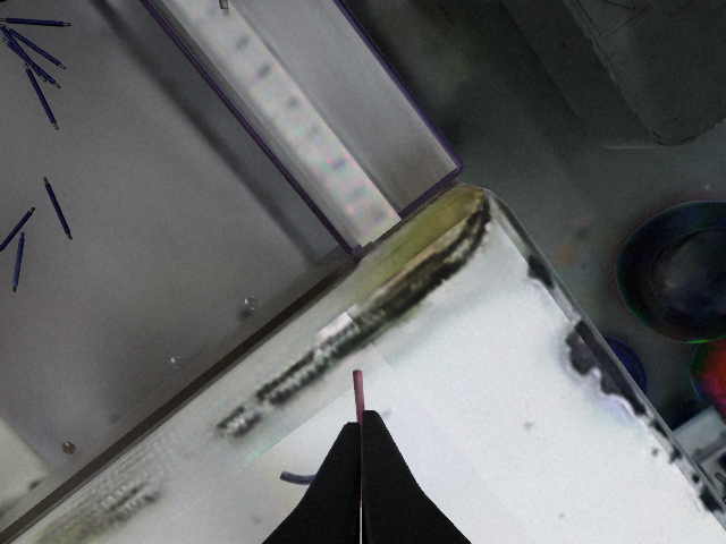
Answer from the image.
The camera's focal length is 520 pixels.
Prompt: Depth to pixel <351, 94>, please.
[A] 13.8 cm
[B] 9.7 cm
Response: A

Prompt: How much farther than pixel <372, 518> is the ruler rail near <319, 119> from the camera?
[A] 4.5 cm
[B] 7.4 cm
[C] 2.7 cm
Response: B

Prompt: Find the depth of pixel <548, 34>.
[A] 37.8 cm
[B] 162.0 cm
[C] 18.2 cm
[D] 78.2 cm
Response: D

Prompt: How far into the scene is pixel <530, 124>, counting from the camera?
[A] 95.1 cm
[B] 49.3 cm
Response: A

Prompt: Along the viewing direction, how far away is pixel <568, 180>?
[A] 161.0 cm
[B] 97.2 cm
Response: B

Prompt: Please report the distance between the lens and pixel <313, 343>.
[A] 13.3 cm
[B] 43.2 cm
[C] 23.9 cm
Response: A

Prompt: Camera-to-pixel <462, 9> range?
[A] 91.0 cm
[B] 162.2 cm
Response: A

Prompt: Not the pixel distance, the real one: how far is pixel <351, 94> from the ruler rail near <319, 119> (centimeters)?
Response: 1.1 cm.

